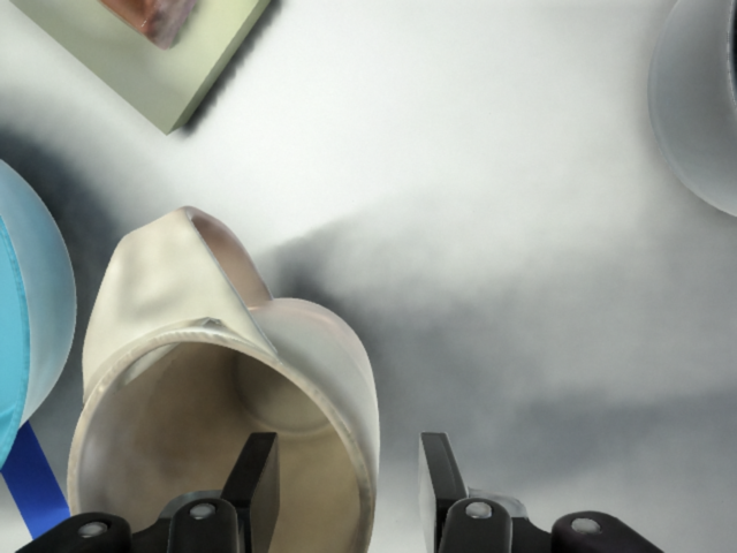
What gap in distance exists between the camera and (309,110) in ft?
0.80

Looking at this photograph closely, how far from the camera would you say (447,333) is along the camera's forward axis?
0.816 ft

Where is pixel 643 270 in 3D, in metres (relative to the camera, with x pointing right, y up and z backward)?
(0.099, 0.002, -0.235)

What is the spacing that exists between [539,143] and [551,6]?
47 mm

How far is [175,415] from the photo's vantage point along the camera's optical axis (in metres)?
0.22

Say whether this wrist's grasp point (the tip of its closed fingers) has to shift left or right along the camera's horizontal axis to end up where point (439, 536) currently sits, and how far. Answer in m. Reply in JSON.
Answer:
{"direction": "right", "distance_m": 0.019}

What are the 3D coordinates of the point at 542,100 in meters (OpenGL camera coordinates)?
(0.062, 0.062, -0.231)

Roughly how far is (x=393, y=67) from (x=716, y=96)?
11.3 cm

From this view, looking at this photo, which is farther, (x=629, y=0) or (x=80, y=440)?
(x=629, y=0)

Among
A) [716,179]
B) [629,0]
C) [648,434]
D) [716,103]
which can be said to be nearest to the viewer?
[716,103]

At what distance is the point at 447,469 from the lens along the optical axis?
145mm

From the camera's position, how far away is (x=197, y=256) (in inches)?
6.62

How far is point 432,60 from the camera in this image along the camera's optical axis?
235 mm

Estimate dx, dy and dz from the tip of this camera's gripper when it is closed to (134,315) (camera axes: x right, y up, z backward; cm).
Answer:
(-5.5, 4.1, 0.4)

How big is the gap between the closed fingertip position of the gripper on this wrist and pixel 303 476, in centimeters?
7.0

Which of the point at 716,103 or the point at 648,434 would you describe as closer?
the point at 716,103

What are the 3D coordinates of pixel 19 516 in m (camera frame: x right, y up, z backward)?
(-0.155, -0.107, -0.289)

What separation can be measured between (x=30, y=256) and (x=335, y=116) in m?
0.12

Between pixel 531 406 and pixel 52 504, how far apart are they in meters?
0.21

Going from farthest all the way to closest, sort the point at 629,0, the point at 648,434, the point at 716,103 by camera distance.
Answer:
the point at 648,434 > the point at 629,0 > the point at 716,103

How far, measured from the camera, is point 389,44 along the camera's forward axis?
0.776 feet

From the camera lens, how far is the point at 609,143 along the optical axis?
0.23 m

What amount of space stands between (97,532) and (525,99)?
0.19m

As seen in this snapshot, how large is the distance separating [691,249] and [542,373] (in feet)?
0.23

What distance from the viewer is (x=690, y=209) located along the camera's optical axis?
22.9cm

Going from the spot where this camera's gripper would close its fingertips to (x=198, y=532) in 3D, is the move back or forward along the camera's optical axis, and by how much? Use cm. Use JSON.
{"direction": "back", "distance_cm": 5.5}

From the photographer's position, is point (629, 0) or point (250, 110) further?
point (250, 110)
